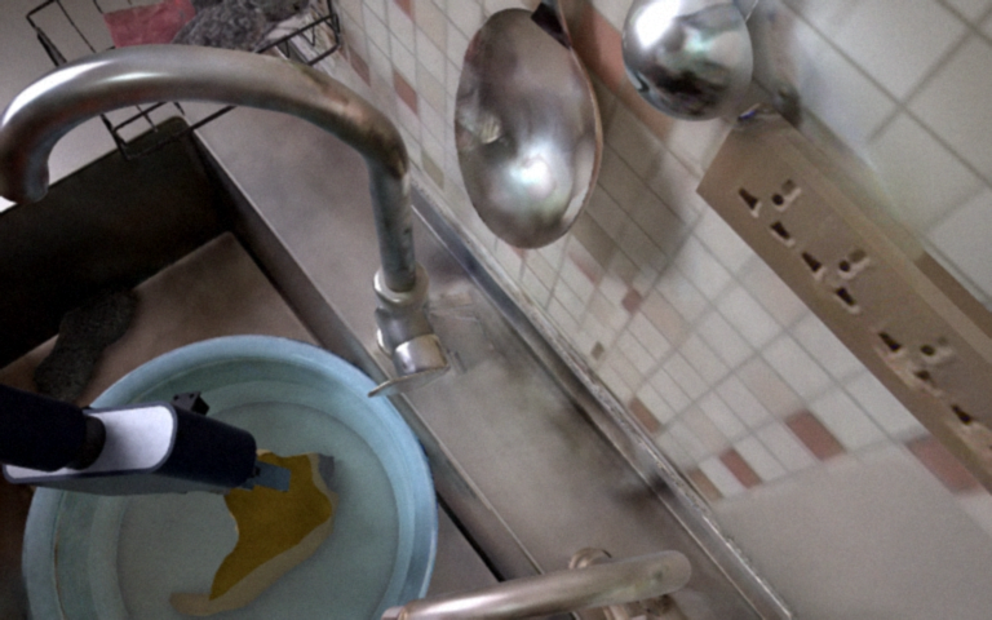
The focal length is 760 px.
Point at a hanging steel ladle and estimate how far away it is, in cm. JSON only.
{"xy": [554, 113], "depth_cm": 40.5}
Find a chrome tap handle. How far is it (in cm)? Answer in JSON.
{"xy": [421, 351], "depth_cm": 55.6}
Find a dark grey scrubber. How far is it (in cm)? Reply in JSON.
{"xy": [66, 376], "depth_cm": 81.4}
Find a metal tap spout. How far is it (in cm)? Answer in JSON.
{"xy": [231, 72], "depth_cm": 32.4}
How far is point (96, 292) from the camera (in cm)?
85.4
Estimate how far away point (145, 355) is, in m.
0.85
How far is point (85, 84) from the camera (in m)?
0.31
